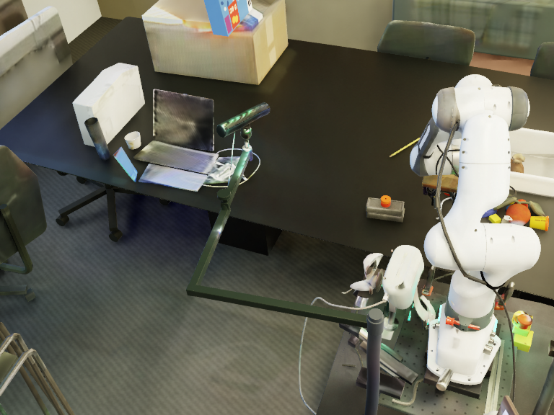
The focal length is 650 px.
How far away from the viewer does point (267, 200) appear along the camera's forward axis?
2.390m

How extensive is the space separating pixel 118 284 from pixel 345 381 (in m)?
1.692

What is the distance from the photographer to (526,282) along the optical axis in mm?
2024

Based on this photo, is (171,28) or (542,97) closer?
(542,97)

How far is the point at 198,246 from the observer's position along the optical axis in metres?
3.261

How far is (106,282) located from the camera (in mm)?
3138

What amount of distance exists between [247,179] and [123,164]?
473mm

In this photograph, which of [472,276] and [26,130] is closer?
[472,276]

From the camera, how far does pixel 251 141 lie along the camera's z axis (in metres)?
2.655

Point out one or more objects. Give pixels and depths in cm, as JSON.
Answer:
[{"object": "laptop", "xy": [179, 129], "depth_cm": 263.9}, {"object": "white curved gadget", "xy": [374, 258], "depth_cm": 181.8}, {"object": "dark cylinder", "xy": [90, 124], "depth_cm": 255.2}]

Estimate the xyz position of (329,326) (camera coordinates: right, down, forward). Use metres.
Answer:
(0.229, 0.522, 2.846)

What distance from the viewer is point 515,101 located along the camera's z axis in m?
1.478

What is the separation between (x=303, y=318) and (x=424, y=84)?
3.815 feet

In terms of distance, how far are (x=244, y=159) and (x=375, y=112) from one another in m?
1.175

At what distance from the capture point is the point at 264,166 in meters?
2.535

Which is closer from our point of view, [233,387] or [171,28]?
[233,387]

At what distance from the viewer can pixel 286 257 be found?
3162 mm

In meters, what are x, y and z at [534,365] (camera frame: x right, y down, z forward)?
(0.672, 0.413, 1.695)
